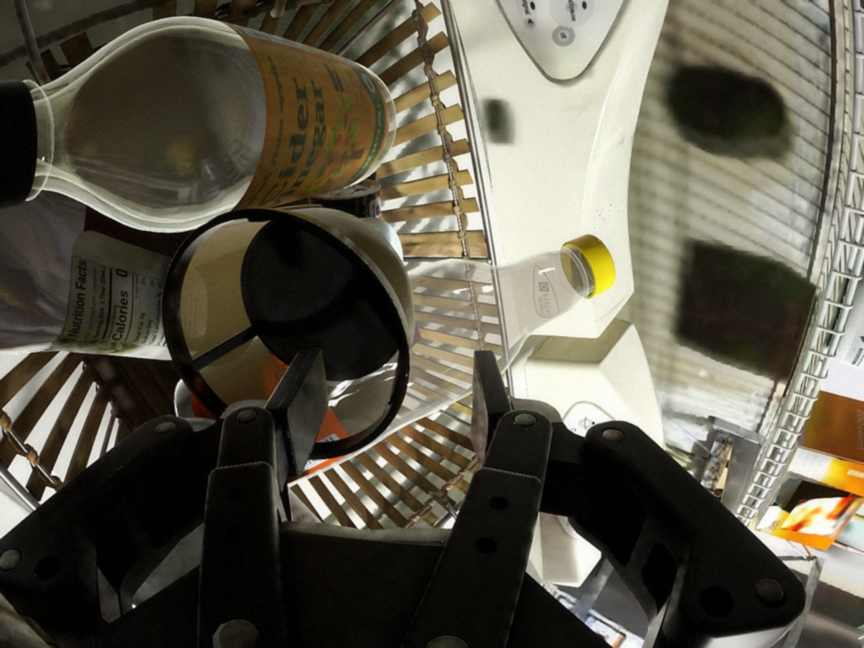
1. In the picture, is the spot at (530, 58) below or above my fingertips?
In the picture, the spot at (530, 58) is above the fingertips.
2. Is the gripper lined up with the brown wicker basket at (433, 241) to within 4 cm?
yes
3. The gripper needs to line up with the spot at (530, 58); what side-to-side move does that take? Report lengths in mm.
Roughly 87 mm to the right.
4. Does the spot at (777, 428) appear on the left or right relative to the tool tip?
Right, that's it.
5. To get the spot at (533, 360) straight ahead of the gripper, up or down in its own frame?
Go down.
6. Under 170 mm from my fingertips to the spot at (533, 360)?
no
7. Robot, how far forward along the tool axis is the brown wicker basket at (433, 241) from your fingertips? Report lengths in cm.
Estimated 13.2 cm.
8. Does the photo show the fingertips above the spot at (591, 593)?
Yes.
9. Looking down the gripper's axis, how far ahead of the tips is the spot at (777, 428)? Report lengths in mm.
The spot at (777, 428) is 145 mm ahead.
